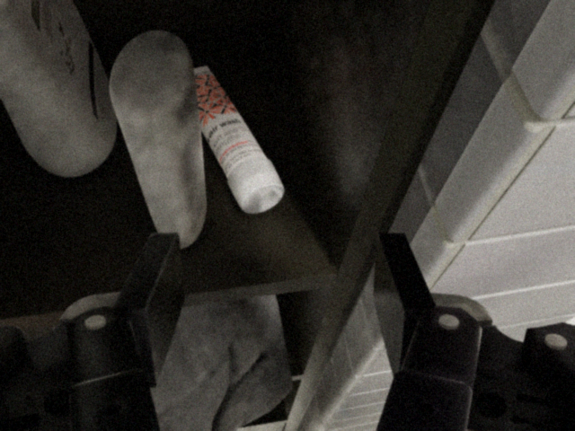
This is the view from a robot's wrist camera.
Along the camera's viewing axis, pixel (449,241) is 21.7 cm out.
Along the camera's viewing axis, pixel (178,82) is 21.4 cm out.
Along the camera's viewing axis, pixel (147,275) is 13.0 cm out.
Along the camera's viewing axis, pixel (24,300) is 29.5 cm out.
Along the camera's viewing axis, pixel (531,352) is 10.2 cm out.
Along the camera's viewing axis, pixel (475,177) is 18.6 cm out.
